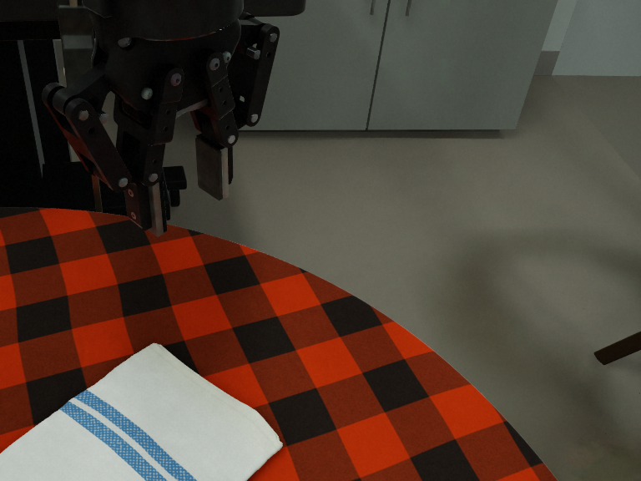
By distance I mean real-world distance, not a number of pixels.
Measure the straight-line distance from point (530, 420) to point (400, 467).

107 cm

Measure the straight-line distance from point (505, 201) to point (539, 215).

10 cm

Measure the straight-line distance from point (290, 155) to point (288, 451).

167 cm

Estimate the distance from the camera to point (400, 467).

50 cm

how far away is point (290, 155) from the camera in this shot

212 cm

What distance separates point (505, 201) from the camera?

206 cm

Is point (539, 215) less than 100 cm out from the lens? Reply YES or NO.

NO

